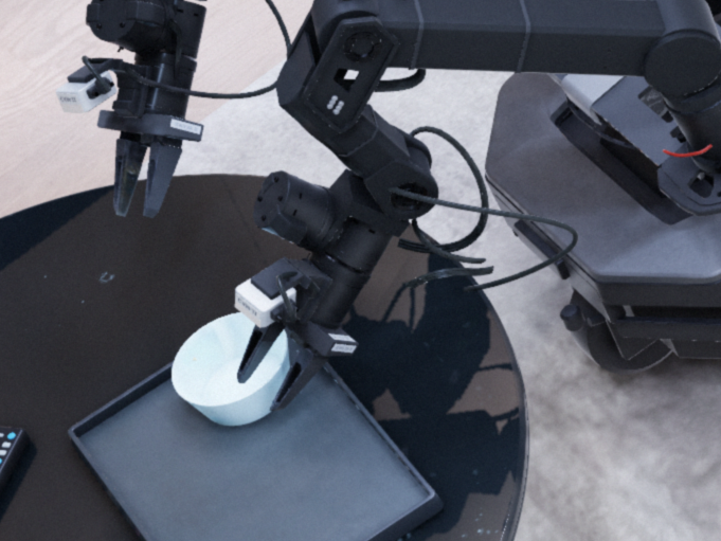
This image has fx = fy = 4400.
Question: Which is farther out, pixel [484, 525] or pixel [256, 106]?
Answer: pixel [256, 106]

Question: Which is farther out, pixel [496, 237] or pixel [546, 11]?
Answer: pixel [496, 237]

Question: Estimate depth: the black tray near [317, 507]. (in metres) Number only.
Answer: 4.04

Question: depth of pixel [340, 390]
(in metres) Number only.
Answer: 4.14

